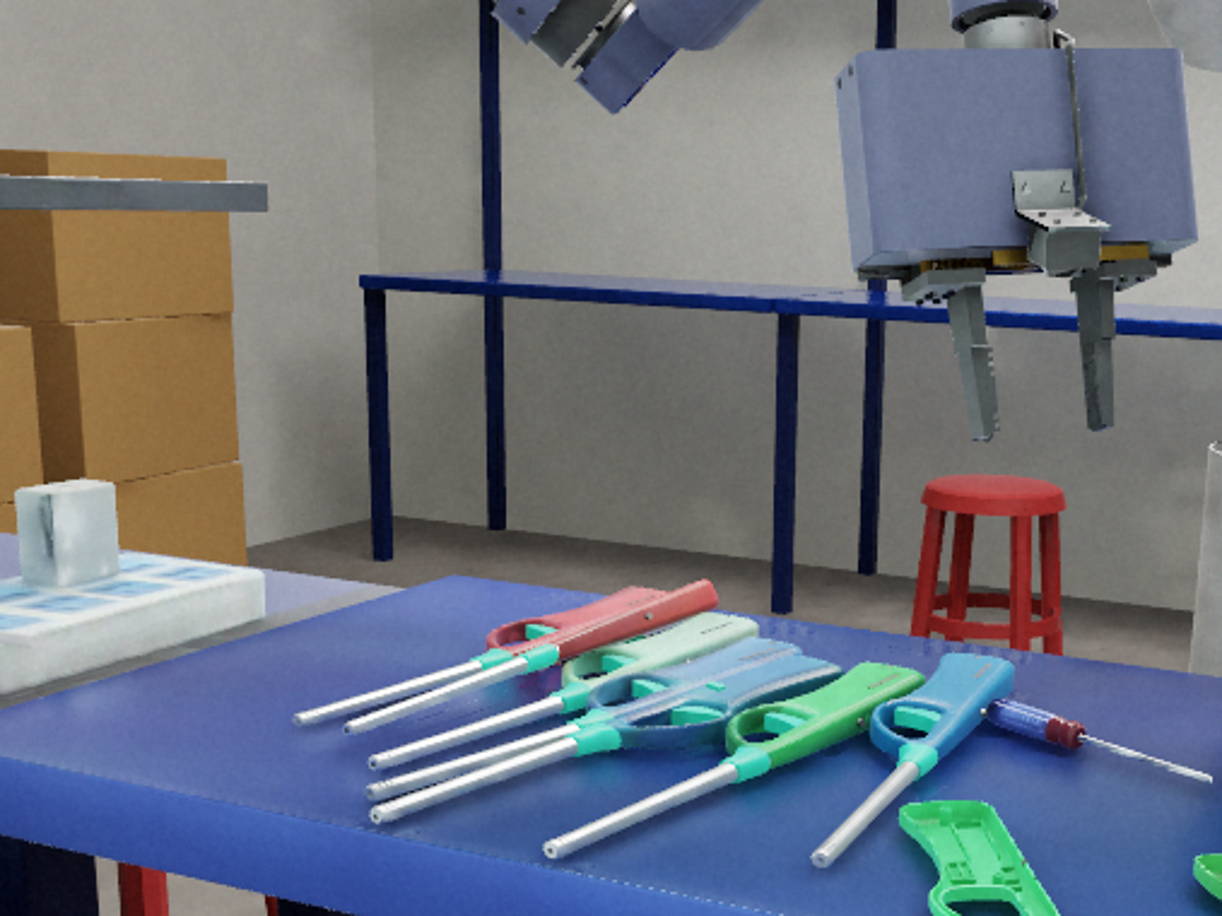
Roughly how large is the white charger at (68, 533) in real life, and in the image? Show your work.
Actual size ≈ 5.9 cm
Opposite edges: (64, 482), (72, 585)
Apparent size = √((72 − 64)² + (585 − 482)²) = 103 px
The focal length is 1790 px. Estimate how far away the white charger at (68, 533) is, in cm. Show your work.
Depth = focal length × actual size ÷ apparent size = 1790 × 5.9 ÷ 103 = 102.5 cm
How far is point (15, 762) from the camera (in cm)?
75.4
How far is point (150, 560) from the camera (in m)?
1.11
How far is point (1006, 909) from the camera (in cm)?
62.9
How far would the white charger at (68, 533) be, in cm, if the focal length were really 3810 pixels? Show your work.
Depth = focal length × actual size ÷ apparent size = 3810 × 5.9 ÷ 103 = 218.2 cm
